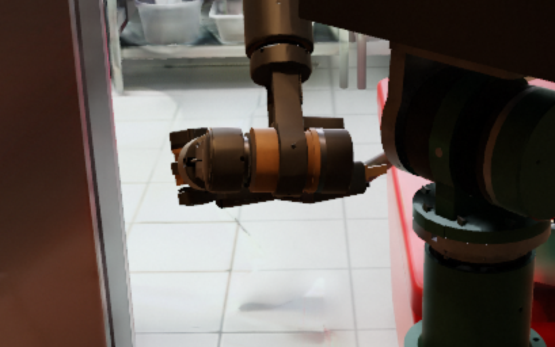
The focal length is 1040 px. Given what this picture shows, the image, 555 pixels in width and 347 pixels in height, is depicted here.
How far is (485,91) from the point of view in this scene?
2.868 feet

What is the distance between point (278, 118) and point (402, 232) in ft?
1.98

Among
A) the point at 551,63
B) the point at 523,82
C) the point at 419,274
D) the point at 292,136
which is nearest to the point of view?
the point at 551,63

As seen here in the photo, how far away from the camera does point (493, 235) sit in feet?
2.89

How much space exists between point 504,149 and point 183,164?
0.43 metres

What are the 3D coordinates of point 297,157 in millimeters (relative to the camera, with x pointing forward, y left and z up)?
(1018, -20, 15)

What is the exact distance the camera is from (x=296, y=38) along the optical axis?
1070mm

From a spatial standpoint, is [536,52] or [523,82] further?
[523,82]

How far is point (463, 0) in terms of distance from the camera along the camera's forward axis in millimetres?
795

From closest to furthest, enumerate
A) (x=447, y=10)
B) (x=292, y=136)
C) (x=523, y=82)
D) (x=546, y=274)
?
(x=447, y=10)
(x=523, y=82)
(x=292, y=136)
(x=546, y=274)

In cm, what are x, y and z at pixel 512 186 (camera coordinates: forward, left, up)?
(83.3, -18.8, -1.0)

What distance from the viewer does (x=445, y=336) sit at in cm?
94.6

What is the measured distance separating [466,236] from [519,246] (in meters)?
0.05

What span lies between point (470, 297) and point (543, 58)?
10.17 inches

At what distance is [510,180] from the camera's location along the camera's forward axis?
832 millimetres

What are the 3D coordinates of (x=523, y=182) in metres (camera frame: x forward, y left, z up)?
(0.831, -0.196, -0.007)

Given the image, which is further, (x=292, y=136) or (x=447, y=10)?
(x=292, y=136)

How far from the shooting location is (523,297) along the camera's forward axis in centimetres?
93.1

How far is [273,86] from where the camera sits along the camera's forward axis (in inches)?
41.68

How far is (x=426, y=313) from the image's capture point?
3.164ft

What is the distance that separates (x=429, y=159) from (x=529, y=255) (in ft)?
0.47

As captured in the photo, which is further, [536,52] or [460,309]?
[460,309]

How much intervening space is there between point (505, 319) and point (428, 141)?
0.18 metres
